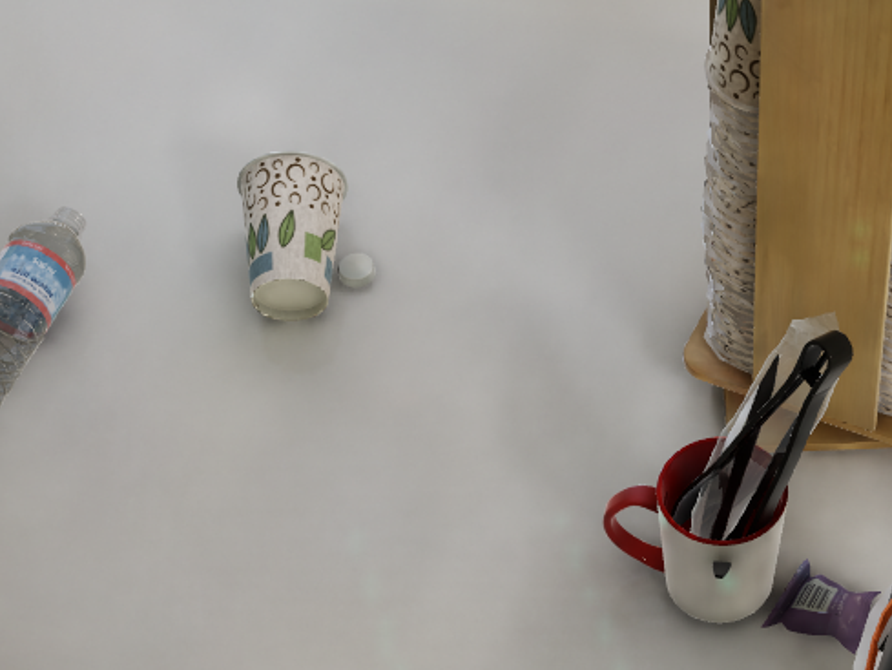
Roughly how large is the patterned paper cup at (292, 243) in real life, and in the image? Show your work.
Physical size ≈ 13.3 cm
Edges: (292, 151), (292, 321)
Size in pixels = 321 − 151 = 170 px
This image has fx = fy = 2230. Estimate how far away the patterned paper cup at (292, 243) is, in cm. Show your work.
Distance = focal length × physical size ÷ size in pixels = 2230 × 13.3 ÷ 170 = 174.5 cm
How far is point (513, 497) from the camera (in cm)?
162.5
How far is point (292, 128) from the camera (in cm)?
187.9
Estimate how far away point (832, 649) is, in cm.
153.1
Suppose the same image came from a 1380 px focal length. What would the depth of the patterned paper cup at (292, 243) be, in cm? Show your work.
Distance = focal length × physical size ÷ size in pixels = 1380 × 13.3 ÷ 170 = 108.0 cm
